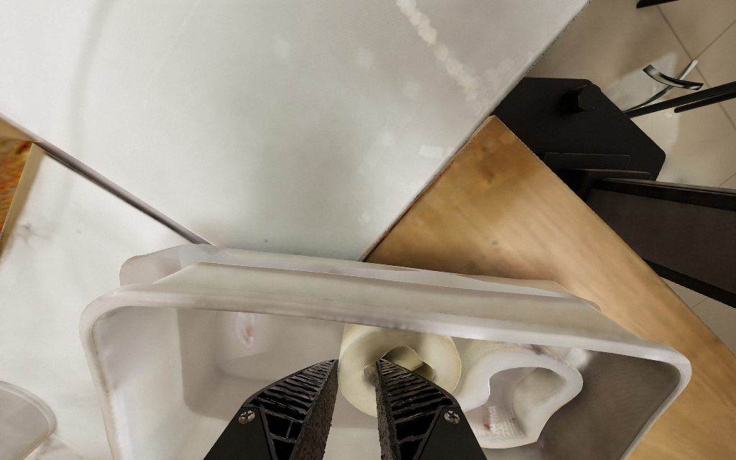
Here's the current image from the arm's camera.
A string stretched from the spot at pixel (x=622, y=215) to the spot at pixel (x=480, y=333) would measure 57.0 cm.
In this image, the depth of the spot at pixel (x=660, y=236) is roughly 37.4 cm.
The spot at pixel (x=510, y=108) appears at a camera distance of 53.6 cm.
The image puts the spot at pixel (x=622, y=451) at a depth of 11.2 cm.
